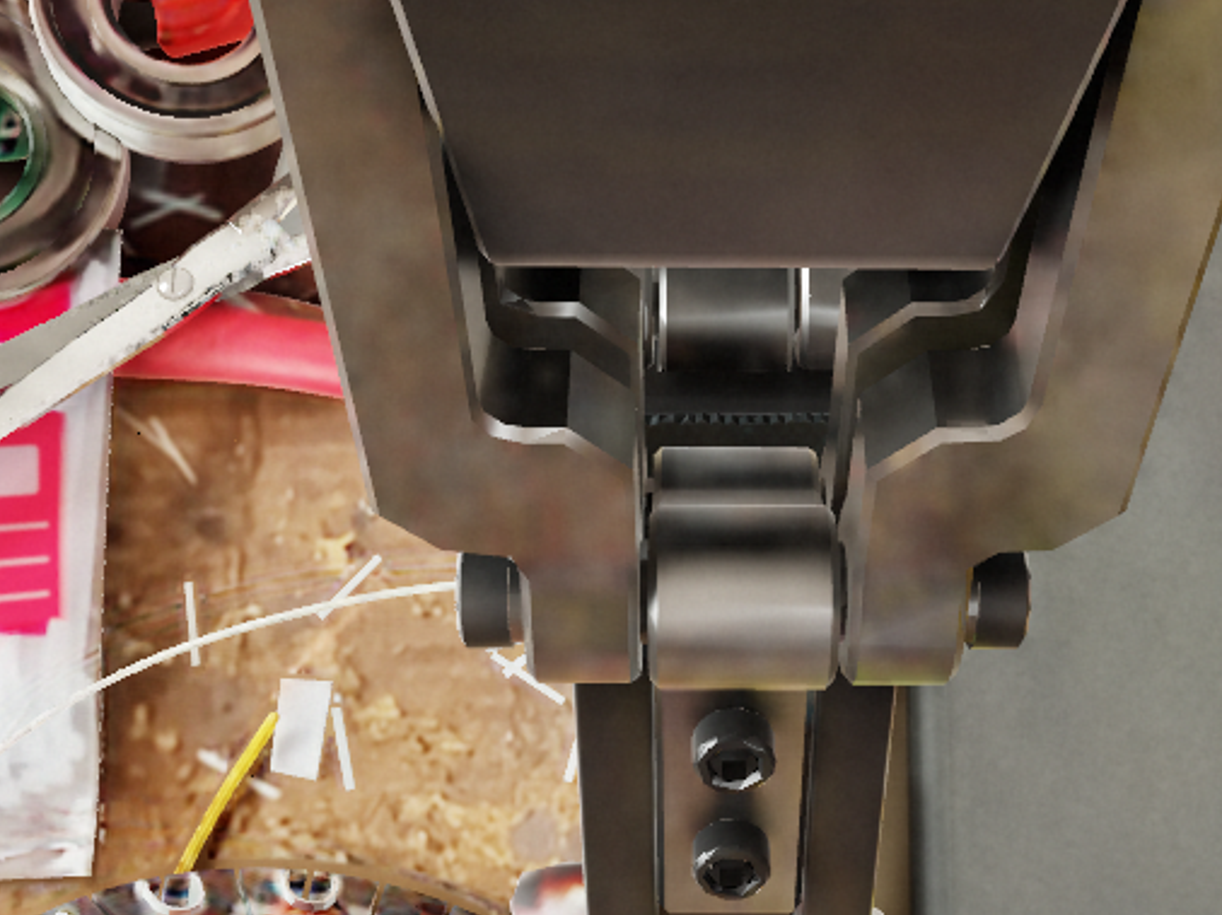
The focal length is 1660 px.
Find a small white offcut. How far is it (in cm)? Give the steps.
Location: (300, 718)
Edge pixels: (295, 774), (306, 680)
Apparent size = √((306 − 295)² + (774 − 680)²) = 95 px
Physical size ≈ 2.0 cm
Depth = focal length × physical size / apparent size = 1660 × 2.0 / 95 = 34.9 cm
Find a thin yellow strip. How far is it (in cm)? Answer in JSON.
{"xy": [225, 790], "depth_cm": 35.1}
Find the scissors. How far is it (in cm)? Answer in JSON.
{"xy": [252, 235], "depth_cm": 35.7}
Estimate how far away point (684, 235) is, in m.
0.072
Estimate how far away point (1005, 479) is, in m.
0.078
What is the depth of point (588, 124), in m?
0.062
